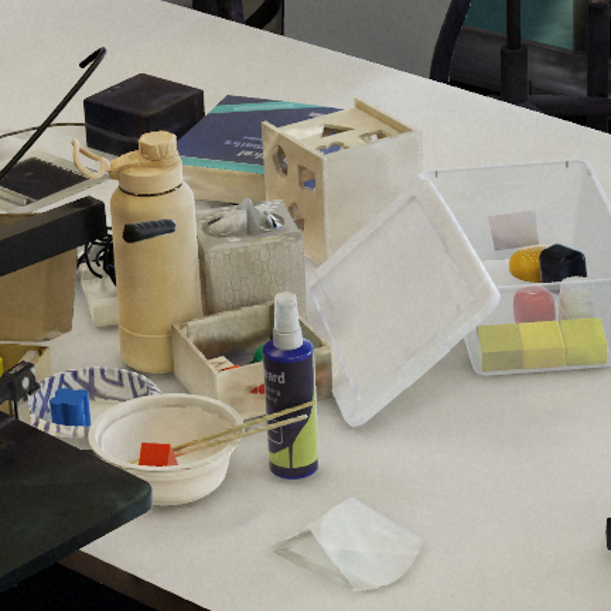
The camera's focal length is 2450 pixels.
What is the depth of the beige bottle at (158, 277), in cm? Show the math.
Actual span ≈ 9.0 cm
Opposite edges: (115, 281), (199, 275)
Span in pixels = √((199 - 115)² + (281 - 275)²) = 84 px
Distance = focal length × actual span / span in pixels = 2450 × 9.0 / 84 = 262.5 cm
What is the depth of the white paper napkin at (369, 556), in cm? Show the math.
Actual span ≈ 9.9 cm
Opposite edges: (309, 523), (402, 575)
Span in pixels = √((402 - 309)² + (575 - 523)²) = 107 px
Distance = focal length × actual span / span in pixels = 2450 × 9.9 / 107 = 226.7 cm
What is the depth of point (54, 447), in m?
2.251
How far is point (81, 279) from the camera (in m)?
2.872
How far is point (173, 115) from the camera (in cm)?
320.5
